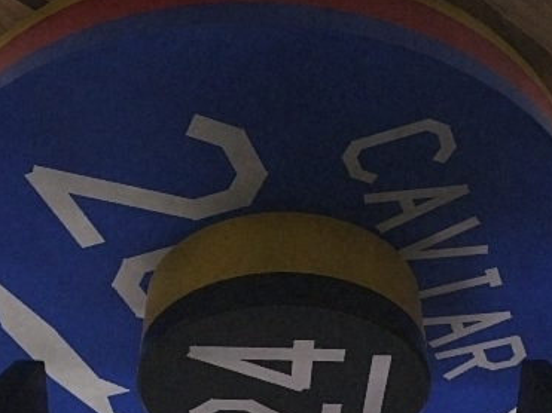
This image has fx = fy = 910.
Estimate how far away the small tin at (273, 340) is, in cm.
14.7
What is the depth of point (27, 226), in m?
0.155
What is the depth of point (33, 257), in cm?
16.0
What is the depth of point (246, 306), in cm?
13.8
